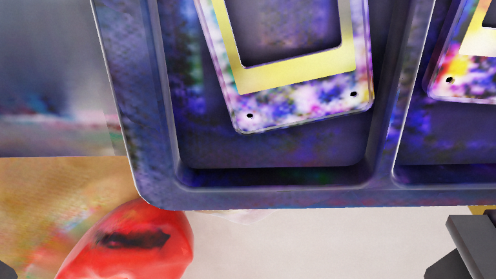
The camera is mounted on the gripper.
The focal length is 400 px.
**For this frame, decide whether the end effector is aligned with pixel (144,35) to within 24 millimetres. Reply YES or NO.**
NO

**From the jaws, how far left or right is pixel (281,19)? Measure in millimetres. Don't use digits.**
right: seventeen millimetres

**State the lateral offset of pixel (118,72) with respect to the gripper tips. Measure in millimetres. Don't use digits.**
left: thirty-five millimetres

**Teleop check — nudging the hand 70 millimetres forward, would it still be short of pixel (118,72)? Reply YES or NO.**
NO

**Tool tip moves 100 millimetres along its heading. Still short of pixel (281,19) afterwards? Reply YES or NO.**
NO

